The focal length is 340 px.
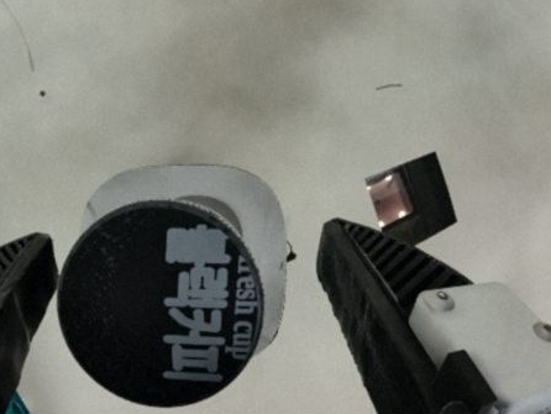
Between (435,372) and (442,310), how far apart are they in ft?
0.043

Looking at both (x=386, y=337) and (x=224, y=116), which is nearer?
(x=386, y=337)

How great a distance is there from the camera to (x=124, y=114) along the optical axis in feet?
0.689

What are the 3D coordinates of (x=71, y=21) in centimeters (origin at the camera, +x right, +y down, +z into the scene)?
(-14.8, -14.7, 20.3)

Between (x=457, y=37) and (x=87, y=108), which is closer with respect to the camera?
(x=87, y=108)

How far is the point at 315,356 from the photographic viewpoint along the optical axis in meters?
0.231

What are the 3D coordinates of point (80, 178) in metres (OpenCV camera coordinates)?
(-0.129, -0.021, 0.204)

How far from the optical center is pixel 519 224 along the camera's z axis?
0.269 meters

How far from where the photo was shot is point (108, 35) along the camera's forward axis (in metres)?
0.208

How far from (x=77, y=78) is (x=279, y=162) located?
15.6 centimetres

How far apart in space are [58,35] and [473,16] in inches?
14.51

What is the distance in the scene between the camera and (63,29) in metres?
0.202

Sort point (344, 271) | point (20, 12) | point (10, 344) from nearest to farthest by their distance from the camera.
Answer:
point (10, 344) < point (344, 271) < point (20, 12)

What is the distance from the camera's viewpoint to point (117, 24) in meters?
0.210

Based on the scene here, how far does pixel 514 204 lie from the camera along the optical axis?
26.8 centimetres

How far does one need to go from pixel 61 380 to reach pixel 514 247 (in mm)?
399

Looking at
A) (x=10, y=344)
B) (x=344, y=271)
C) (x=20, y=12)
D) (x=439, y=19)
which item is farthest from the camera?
(x=439, y=19)

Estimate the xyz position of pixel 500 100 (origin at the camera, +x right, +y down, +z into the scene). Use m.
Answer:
(0.215, -0.101, 0.269)

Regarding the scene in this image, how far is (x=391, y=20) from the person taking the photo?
0.816 ft

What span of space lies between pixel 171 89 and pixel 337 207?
0.139m

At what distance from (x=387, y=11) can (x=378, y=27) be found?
0.022m

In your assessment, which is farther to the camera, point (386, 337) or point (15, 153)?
point (15, 153)

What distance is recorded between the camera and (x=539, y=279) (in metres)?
0.276
